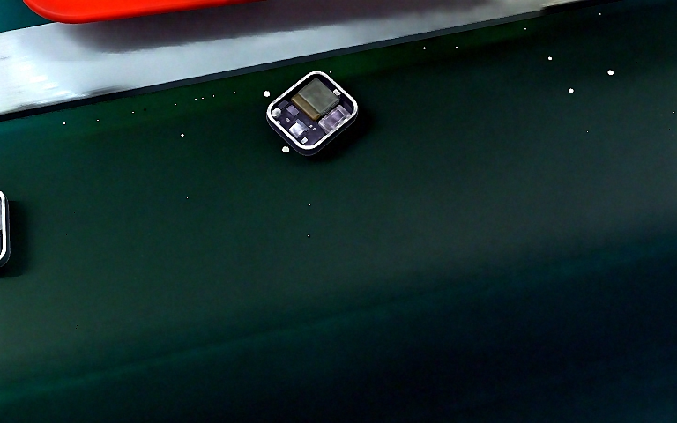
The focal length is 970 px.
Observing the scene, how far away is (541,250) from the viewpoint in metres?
0.53

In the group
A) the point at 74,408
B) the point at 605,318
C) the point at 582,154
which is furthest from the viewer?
the point at 582,154

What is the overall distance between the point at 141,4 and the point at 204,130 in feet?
0.25

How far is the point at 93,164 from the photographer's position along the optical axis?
0.54m

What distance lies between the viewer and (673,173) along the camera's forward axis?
0.55 meters

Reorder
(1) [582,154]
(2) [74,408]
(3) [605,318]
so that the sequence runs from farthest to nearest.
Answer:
(1) [582,154]
(3) [605,318]
(2) [74,408]

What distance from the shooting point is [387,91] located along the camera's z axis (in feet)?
1.86

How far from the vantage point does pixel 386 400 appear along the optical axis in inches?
19.36

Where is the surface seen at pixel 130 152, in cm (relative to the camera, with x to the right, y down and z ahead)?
(-11.6, -3.3, 54.3)

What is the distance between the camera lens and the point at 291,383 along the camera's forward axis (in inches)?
19.41

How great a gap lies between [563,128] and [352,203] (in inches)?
5.23

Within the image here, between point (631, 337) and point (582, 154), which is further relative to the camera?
point (582, 154)

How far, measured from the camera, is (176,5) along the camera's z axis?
1.760ft

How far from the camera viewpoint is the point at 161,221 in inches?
20.72

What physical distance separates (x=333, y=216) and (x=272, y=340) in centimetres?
7.8

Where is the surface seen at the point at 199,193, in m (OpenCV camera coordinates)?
(-0.076, -0.010, 0.534)

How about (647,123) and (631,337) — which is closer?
(631,337)

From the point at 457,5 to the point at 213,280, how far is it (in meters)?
0.22

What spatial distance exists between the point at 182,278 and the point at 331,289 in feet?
0.26

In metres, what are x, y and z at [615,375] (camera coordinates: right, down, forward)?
(0.143, 0.085, 0.502)

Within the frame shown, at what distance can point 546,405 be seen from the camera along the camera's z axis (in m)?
0.49

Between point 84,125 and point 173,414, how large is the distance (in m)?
0.17

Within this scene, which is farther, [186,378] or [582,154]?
[582,154]
